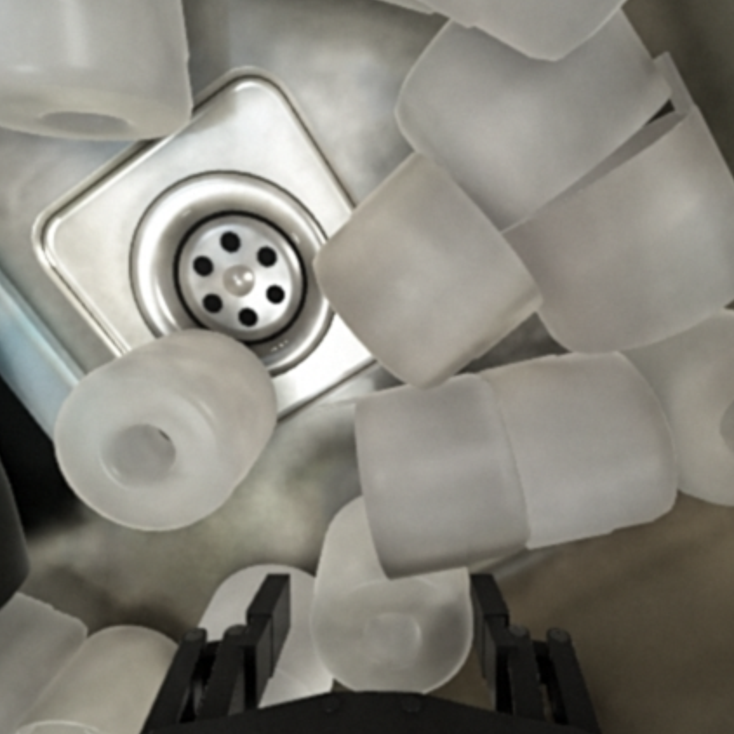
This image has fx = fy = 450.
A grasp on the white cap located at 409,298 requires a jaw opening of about 3.9 cm.
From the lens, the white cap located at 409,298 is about 10.1 cm away.
